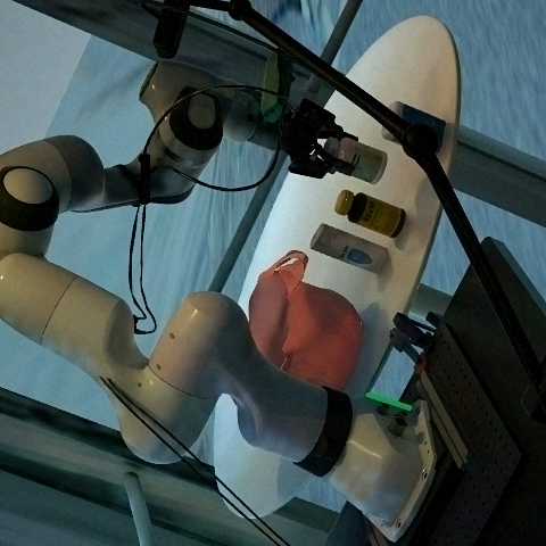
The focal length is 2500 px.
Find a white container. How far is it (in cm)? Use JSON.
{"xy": [362, 248], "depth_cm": 395.9}
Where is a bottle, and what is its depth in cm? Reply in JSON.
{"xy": [381, 220], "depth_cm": 393.9}
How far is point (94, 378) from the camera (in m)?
3.409
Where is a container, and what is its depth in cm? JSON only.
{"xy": [369, 165], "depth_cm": 390.6}
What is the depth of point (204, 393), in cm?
337.9
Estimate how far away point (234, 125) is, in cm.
382.6
